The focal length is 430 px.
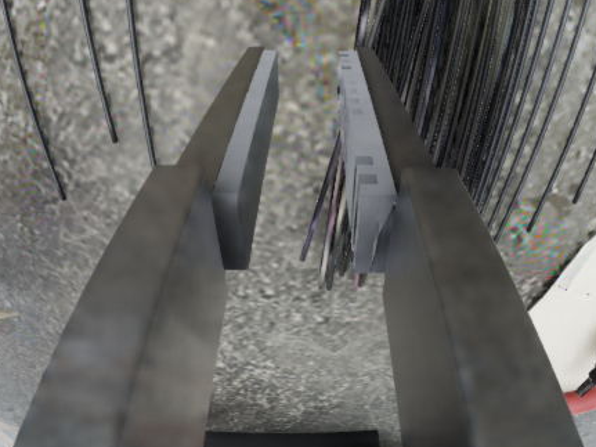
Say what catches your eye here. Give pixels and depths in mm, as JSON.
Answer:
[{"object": "spoke", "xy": [20, 67], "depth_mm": 128}]

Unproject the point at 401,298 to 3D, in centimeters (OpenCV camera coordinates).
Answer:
(1.0, 0.8, 4.2)

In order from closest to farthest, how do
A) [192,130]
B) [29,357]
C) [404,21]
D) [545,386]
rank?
[545,386]
[404,21]
[192,130]
[29,357]

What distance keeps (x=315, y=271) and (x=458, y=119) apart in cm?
9.1

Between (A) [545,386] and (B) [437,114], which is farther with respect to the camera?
(B) [437,114]

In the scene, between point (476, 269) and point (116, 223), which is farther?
point (116, 223)

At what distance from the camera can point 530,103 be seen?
13.5 centimetres

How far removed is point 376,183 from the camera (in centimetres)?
4.7

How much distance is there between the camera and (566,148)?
14.3cm

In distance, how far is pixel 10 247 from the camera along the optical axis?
0.624 ft

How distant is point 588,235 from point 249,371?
0.203 metres

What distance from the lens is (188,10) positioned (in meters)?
0.120

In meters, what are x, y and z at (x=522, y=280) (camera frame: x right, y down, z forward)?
(0.112, 0.030, 0.195)

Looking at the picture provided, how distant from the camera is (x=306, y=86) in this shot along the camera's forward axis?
136 millimetres

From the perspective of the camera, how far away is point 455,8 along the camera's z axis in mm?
109

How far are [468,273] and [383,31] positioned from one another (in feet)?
0.339

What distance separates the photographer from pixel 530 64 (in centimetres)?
12.5

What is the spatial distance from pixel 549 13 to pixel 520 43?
0.015 metres
